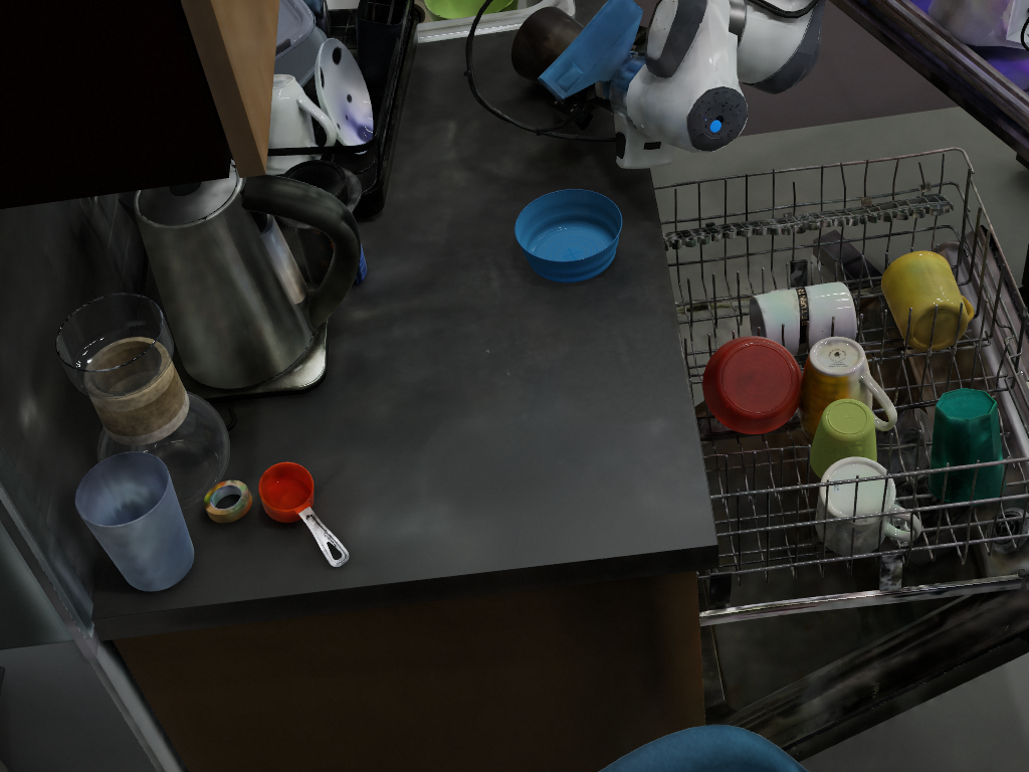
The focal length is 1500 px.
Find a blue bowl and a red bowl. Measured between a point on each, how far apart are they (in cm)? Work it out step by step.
Blue bowl: pixel (577, 227), depth ≈ 172.9 cm
Red bowl: pixel (744, 377), depth ≈ 176.0 cm
Difference in the image plane ≈ 26.2 cm
Depth difference = 176.0 - 172.9 = 3.1 cm
Total distance = √(difference in the image plane² + depth difference²) = √(26.2² + 3.1²) = 26.4 cm
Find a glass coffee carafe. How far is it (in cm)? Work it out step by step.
Position in the image: (91, 342)
Edge pixels: (83, 304), (196, 503)
Apparent size = √((196 - 83)² + (503 - 304)²) = 229 px
Real size ≈ 22.4 cm
Depth = focal length × real size / apparent size = 1500 × 22.4 / 229 = 146.7 cm
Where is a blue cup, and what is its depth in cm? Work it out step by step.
Position in the image: (138, 544)
Edge pixels: (111, 456), (156, 590)
Apparent size = √((156 - 111)² + (590 - 456)²) = 141 px
Real size ≈ 13.7 cm
Depth = focal length × real size / apparent size = 1500 × 13.7 / 141 = 145.7 cm
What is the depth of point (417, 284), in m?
1.70
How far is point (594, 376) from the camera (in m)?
1.57
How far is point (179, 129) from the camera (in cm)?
101.9
